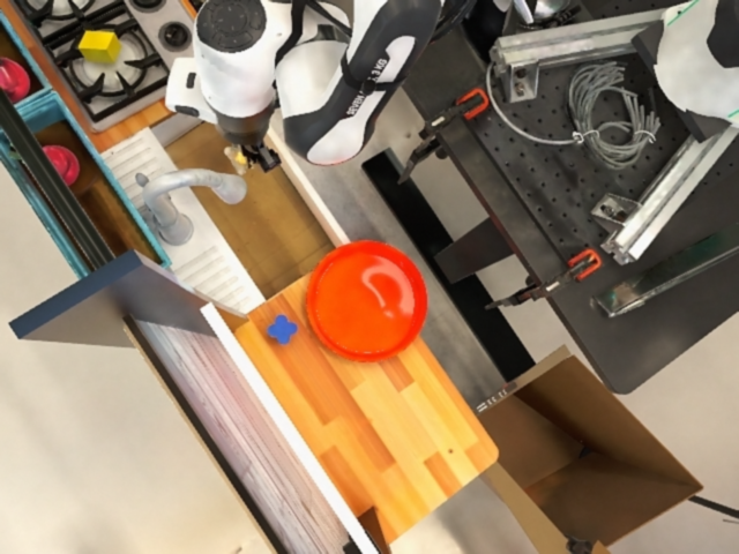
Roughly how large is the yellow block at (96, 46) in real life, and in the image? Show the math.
Actual size ≈ 5.9 cm
Edge pixels: (78, 45), (121, 48)
Size in the image = sqrt((121 - 78)^2 + (48 - 45)^2) = 43 px
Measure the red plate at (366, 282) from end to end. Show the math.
Actual size ≈ 18.2 cm
Edge pixels: (366, 241), (366, 362)
Size in the image = 362 - 241 = 121 px
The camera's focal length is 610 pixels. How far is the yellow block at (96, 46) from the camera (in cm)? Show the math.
Depth = focal length * actual size / size in the image = 610 * 5.9 / 43 = 83.7 cm
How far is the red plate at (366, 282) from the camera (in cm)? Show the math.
Depth = focal length * actual size / size in the image = 610 * 18.2 / 121 = 91.8 cm
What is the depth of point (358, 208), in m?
1.530
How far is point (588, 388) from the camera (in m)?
1.157
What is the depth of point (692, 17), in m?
0.761
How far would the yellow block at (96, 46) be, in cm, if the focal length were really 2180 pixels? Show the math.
Depth = focal length * actual size / size in the image = 2180 * 5.9 / 43 = 299.1 cm
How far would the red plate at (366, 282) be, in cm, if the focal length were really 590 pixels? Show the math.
Depth = focal length * actual size / size in the image = 590 * 18.2 / 121 = 88.7 cm
